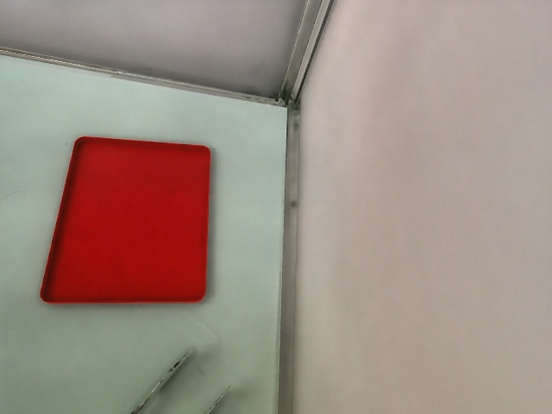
Prompt: what is distance between point (156, 247) and the red box lid at (122, 220)
a) 0.06 m b) 0.04 m c) 0.02 m d) 0.11 m
Response: a) 0.06 m

Prompt: How far is point (433, 10) from where the picture was taken?
a) 0.47 m b) 0.26 m c) 0.85 m
Response: b) 0.26 m

Prompt: Can you tell how far the red box lid at (122, 220) is from the camera?
a) 0.33 m b) 0.82 m c) 0.52 m d) 1.30 m
Response: c) 0.52 m

Prompt: Now find how far point (199, 370) is from point (216, 268).
a) 0.13 m b) 0.09 m c) 0.19 m
Response: a) 0.13 m

Prompt: distance camera point (421, 254)
a) 0.33 m b) 0.23 m c) 0.16 m
Response: b) 0.23 m

Prompt: Which is farther away in this picture, point (199, 370) or point (178, 204)?
a) point (199, 370) b) point (178, 204)
Response: b) point (178, 204)

Prompt: What is the depth value of point (216, 268)?
a) 2.79 m b) 0.52 m c) 1.59 m d) 0.90 m
Response: b) 0.52 m

Prompt: closest to cam between point (518, 170) and point (156, 247)?
a) point (518, 170) b) point (156, 247)
Response: a) point (518, 170)

